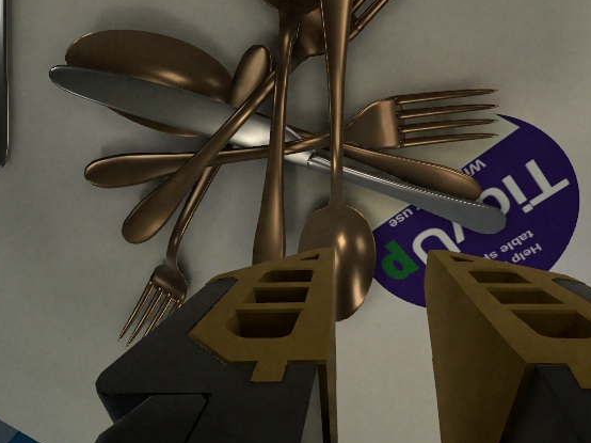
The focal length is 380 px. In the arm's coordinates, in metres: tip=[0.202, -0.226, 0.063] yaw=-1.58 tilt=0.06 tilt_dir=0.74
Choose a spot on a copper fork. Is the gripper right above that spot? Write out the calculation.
Copper fork: at (368, 127)
Going straight down, the gripper lands at: (373, 164)
Gap right in the image ~ -0.003 m
Gap up in the image ~ 0.019 m
Image right, in the arm's axes = (cos(yaw), sin(yaw)) = (cos(-1.58), sin(-1.58)) = (-0.009, -1.000)
Image up, in the arm's axes = (-sin(yaw), cos(yaw)) = (1.000, -0.009)
Move = gap right * image right + gap up * image up = -0.003 * (-0.009, -1.000) + 0.019 * (1.000, -0.009) = (0.019, 0.003) m
Goal = tip + move = (0.202, -0.226) + (0.019, 0.003) = (0.221, -0.223) m
Length of the move = sqrt(0.019**2 + 0.003**2) = 0.019 m
Lined up (within 0.02 m)? 0.019 < 0.02, so yes
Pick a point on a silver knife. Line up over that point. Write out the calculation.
Silver knife: at (165, 104)
Going straight down, the gripper lands at: (373, 164)
Gap right in the image ~ -0.093 m
Gap up in the image ~ 0.032 m
Image right, in the arm's axes = (cos(yaw), sin(yaw)) = (cos(-1.58), sin(-1.58)) = (-0.009, -1.000)
Image up, in the arm's axes = (-sin(yaw), cos(yaw)) = (1.000, -0.009)
Move = gap right * image right + gap up * image up = -0.093 * (-0.009, -1.000) + 0.032 * (1.000, -0.009) = (0.033, 0.093) m
Goal = tip + move = (0.202, -0.226) + (0.033, 0.093) = (0.235, -0.133) m
Length of the move = sqrt(0.033**2 + 0.093**2) = 0.099 m
Lined up already (within 0.02 m)? 0.099 >= 0.02, so no
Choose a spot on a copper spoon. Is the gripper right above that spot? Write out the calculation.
Copper spoon: at (349, 268)
Going straight down, the gripper lands at: (373, 164)
Gap right in the image ~ -0.011 m
Gap up in the image ~ -0.065 m
Image right, in the arm's axes = (cos(yaw), sin(yaw)) = (cos(-1.58), sin(-1.58)) = (-0.009, -1.000)
Image up, in the arm's axes = (-sin(yaw), cos(yaw)) = (1.000, -0.009)
Move = gap right * image right + gap up * image up = -0.011 * (-0.009, -1.000) + (-0.065) * (1.000, -0.009) = (-0.065, 0.012) m
Goal = tip + move = (0.202, -0.226) + (-0.065, 0.012) = (0.137, -0.214) m
Length of the move = sqrt((-0.065)**2 + 0.012**2) = 0.066 m
Lined up (within 0.02 m)? 0.066 >= 0.02, so no
